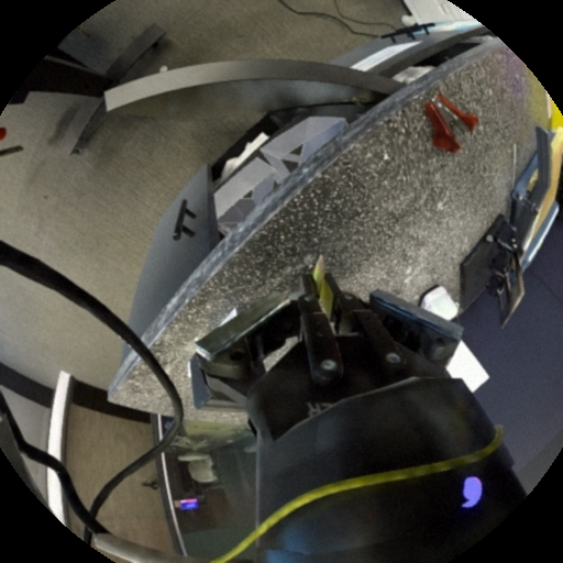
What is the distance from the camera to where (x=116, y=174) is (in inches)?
28.08

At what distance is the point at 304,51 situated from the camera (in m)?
0.600

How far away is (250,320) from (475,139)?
0.326m

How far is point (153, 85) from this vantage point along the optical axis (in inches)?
4.08

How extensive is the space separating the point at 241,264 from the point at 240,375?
0.395 feet

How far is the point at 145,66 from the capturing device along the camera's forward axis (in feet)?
1.543

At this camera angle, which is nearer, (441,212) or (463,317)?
(441,212)

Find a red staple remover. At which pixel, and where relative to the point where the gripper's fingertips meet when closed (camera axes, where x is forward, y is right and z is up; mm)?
[434,109], offset (-50, 108, 153)

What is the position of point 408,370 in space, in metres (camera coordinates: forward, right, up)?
(0.076, 0.051, -0.036)

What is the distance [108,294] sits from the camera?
104.8 cm

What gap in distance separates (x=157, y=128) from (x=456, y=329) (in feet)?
3.445

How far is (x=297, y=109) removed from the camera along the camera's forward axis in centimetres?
44.7

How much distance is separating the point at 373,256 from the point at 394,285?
0.079 m

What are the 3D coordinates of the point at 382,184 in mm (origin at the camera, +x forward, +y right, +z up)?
(177, 91, 88)

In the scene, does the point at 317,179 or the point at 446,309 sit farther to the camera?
the point at 446,309

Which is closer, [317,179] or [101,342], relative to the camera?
[317,179]

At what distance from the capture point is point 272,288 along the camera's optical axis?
21.7cm

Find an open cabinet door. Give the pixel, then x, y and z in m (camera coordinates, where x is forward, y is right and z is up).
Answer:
(195,80), at (0.113, -0.065, 0.152)

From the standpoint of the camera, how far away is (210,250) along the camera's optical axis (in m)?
0.250
